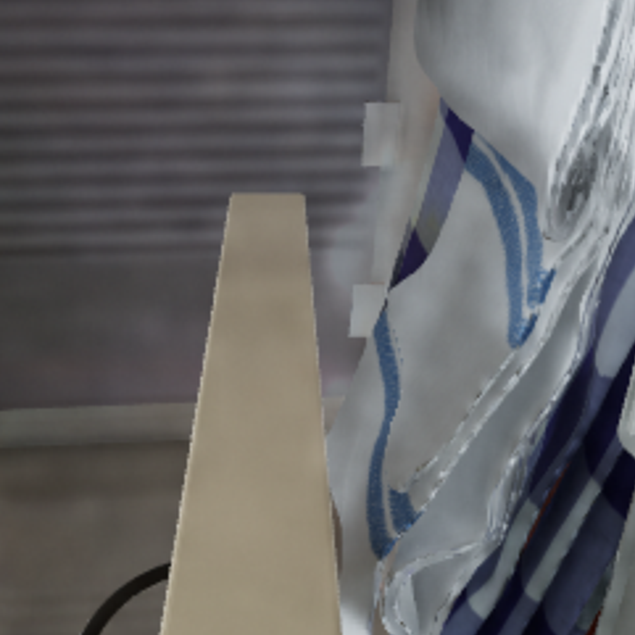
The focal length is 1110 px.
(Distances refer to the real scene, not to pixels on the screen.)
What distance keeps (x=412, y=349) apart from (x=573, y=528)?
13.1 centimetres

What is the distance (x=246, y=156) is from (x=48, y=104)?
0.286ft

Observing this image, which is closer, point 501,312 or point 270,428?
point 270,428

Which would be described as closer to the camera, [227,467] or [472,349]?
[227,467]

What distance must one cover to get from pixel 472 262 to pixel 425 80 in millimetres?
128

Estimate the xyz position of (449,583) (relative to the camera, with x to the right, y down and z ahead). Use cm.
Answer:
(3.9, 8.0, 32.9)

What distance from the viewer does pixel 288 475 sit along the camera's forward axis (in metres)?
0.15

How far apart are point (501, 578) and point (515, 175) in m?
0.13

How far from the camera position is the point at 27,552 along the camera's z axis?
1.681ft

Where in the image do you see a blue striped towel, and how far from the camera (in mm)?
(520,280), 331 mm

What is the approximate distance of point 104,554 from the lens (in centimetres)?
51.3

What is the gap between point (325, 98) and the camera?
49.0cm

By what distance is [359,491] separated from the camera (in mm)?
381

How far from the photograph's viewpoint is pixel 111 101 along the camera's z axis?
0.48 meters

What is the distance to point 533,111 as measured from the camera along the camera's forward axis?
12.24 inches

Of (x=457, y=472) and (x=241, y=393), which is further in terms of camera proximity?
(x=457, y=472)

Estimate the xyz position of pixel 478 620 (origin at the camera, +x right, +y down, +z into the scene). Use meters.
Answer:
(0.047, 0.089, 0.323)

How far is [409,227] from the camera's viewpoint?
0.50 m
